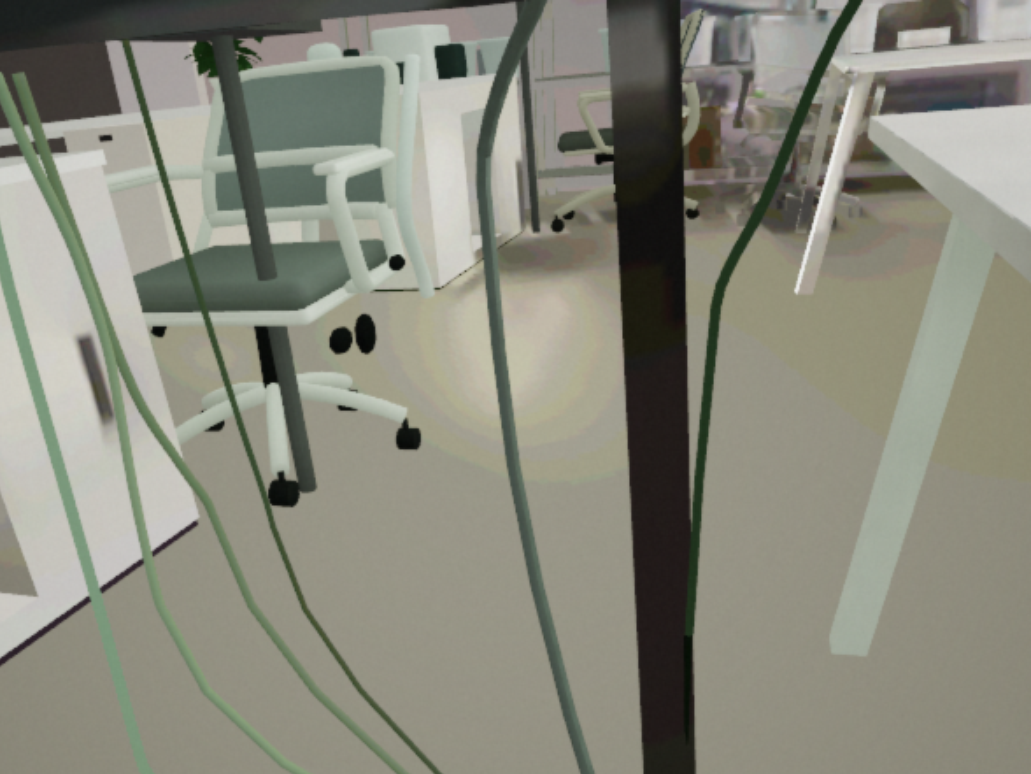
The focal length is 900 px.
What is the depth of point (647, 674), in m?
0.584
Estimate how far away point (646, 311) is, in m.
0.488
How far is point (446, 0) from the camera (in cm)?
31.3
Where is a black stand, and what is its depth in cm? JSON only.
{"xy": [663, 587], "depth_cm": 55.2}
